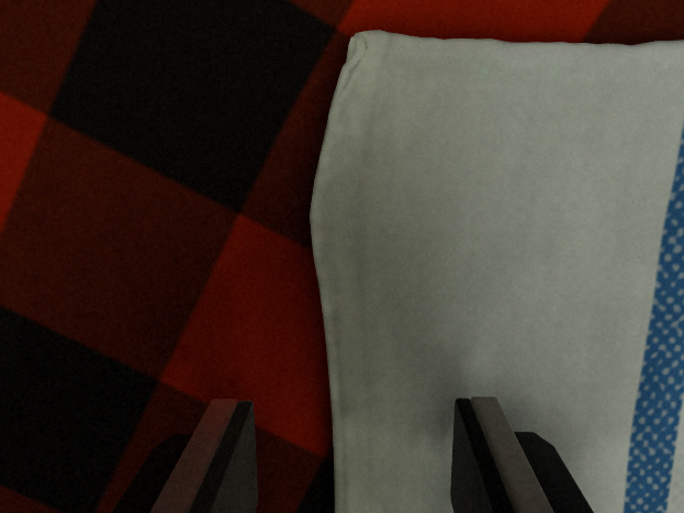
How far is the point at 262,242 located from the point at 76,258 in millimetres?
38

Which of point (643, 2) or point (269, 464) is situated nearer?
point (643, 2)

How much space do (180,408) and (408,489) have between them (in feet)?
0.169

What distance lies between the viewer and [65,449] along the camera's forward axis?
120 millimetres

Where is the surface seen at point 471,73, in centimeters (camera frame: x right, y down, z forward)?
(2.3, -3.2, 9.6)

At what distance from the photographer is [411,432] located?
0.363 ft

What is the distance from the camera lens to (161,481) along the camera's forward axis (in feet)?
0.262

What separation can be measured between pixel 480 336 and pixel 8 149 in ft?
0.322

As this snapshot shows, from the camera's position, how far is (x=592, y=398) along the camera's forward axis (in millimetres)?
109

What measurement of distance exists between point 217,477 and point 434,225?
0.186 ft

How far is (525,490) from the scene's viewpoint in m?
0.071

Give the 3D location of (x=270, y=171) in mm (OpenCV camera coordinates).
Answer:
(-14, -16, 106)

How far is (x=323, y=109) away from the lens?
10.3 cm

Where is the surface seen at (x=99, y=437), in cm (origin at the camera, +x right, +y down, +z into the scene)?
(-5.3, 3.9, 11.9)

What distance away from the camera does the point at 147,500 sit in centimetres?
7.6

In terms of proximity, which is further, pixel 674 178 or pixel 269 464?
pixel 269 464

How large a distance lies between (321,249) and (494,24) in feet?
0.170

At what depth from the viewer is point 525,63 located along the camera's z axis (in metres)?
0.095

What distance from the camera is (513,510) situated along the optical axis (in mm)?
67
